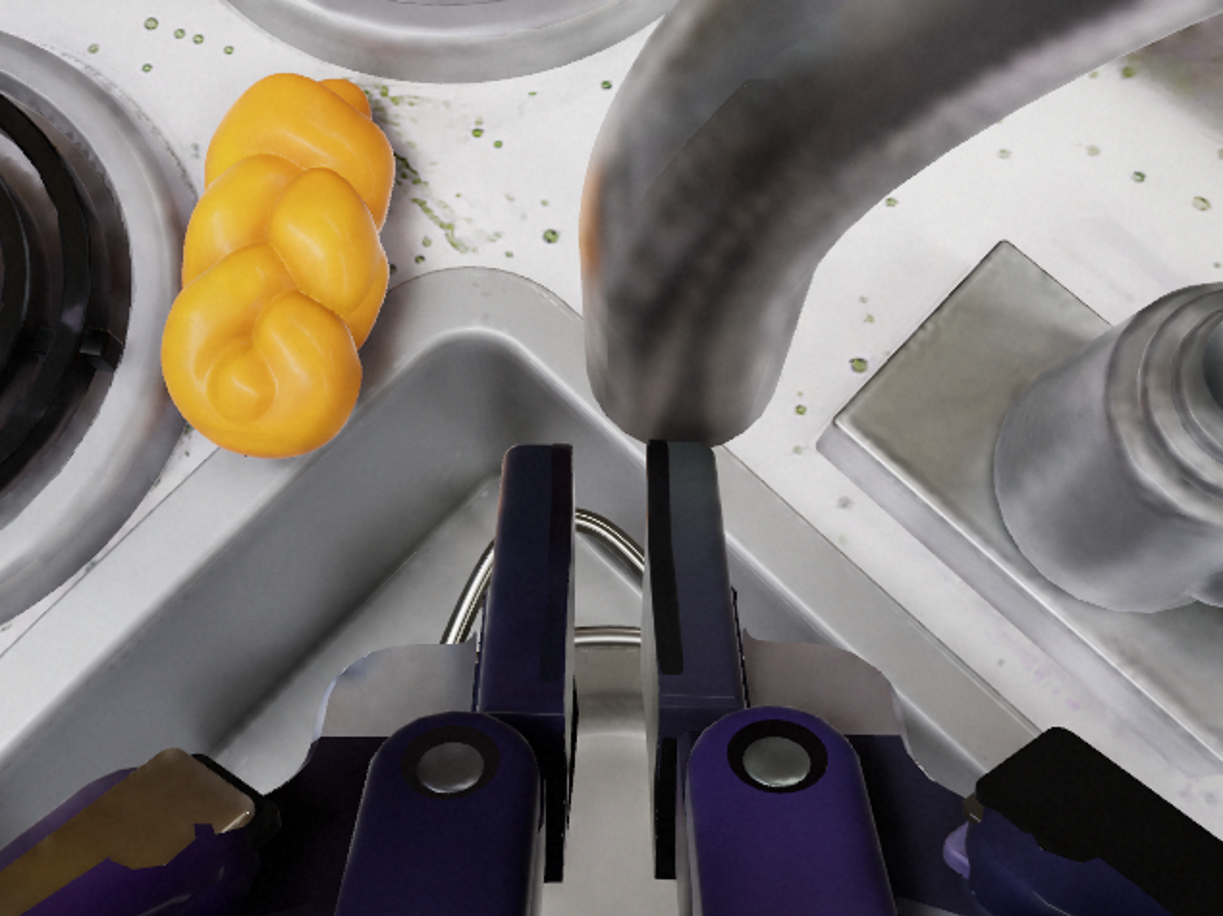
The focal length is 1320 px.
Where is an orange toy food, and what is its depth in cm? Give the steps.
Position in the image: (280, 384)
Edges: (242, 454), (328, 79)
Apparent span = √((328 − 242)² + (454 − 79)²) = 385 px
True span ≈ 7.5 cm
Depth = focal length × true span / apparent span = 1320 × 7.5 / 385 = 25.7 cm
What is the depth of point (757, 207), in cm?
8.4
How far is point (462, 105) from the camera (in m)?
0.275
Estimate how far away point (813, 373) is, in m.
0.258
